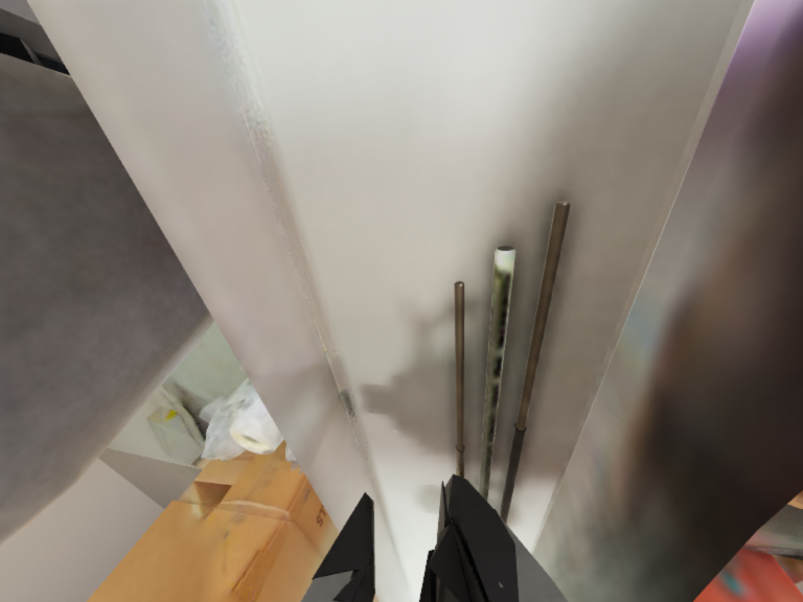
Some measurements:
Would moving the gripper 8 cm in its pointing direction leave it still before the thin rod located at <459, 392>? Yes or no? Answer: No
Are you pointing at the thin rod located at <459, 392> closely enough that the miss is under 2 cm? Yes or no? Answer: No
To center the surface at <471, 40> on the gripper's axis, what sideways and vertical motion is required? Answer: 2 cm to the right, 14 cm up
how far to strafe and how far to raise or lower to aim at the surface at <269, 36> Answer: 4 cm to the left, 15 cm up
For alignment with the surface at <249, 284>, what lateral step should the arm take? Answer: 5 cm to the left
What is the projected distance from the fingertips to the surface at <471, 40> along the approach direction? Answer: Around 1 cm
How far in front of the end effector tip, along its axis, is the surface at <269, 36>? Answer: Around 2 cm
